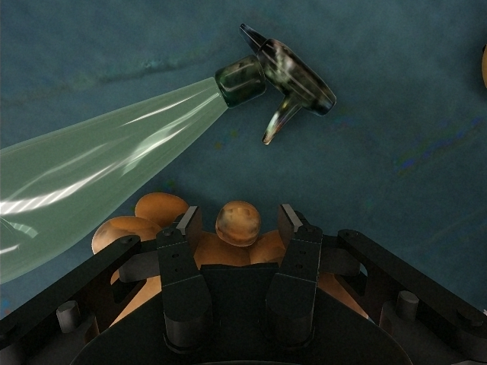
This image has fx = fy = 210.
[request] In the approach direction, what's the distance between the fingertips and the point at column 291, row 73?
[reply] 2.4 centimetres
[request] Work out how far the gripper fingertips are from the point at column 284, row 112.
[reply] 8.7 centimetres
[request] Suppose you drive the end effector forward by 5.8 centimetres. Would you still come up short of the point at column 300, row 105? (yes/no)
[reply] no
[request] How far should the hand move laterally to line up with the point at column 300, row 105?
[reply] right by 4.6 centimetres
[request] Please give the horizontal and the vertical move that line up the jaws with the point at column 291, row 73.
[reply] right by 3.6 centimetres / up by 10.1 centimetres
